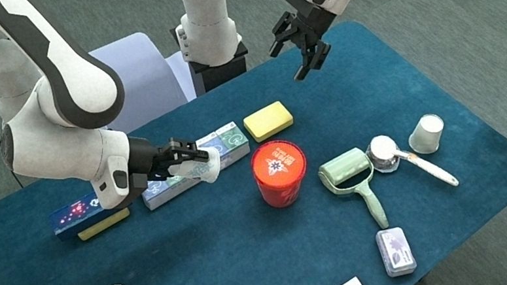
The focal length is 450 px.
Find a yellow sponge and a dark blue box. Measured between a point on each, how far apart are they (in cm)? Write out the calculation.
Yellow sponge: pixel (260, 127), depth ≈ 114.7 cm
Dark blue box: pixel (89, 211), depth ≈ 96.5 cm
Offset across the image ≈ 39.3 cm
Depth offset = 114.7 − 96.5 = 18.2 cm
Distance = √(offset across the image² + depth offset²) = √(39.3² + 18.2²) = 43.3 cm
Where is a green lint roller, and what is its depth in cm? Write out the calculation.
Position in the image: (341, 167)
Opposite edges: (337, 157), (382, 228)
Size in pixels = √((382 − 337)² + (228 − 157)²) = 84 px
Actual size ≈ 18.8 cm
Distance = focal length × actual size / size in pixels = 450 × 18.8 / 84 = 100.7 cm
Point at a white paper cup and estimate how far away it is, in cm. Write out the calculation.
Position in the image: (427, 123)
Opposite edges: (417, 152), (439, 117)
Size in pixels = √((439 − 417)² + (152 − 117)²) = 41 px
Actual size ≈ 10.3 cm
Distance = focal length × actual size / size in pixels = 450 × 10.3 / 41 = 113.0 cm
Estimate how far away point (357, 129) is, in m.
1.176
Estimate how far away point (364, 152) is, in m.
1.130
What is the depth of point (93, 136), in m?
0.741
